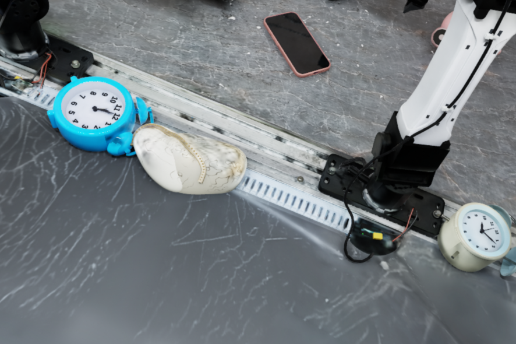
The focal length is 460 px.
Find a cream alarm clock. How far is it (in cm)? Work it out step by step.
Position in the image: (463, 232)
Opposite edges: (480, 269), (488, 205)
Size in pixels = sqrt((488 - 480)**2 + (269 - 205)**2) = 64 px
Actual size ~ 9.5 cm
Distance from the camera = focal length * actual size / size in pixels = 460 * 9.5 / 64 = 68.3 cm
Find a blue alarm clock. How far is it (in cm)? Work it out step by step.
Position in the image: (82, 111)
Opposite edges: (59, 92), (132, 136)
Size in pixels = sqrt((132 - 59)**2 + (136 - 92)**2) = 85 px
Actual size ~ 11.7 cm
Distance from the camera = focal length * actual size / size in pixels = 460 * 11.7 / 85 = 63.3 cm
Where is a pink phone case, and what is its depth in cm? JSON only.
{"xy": [280, 49], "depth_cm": 83.7}
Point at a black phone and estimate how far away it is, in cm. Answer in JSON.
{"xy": [293, 31], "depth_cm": 86.5}
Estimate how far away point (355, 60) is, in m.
0.876
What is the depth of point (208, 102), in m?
0.750
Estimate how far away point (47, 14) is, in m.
0.773
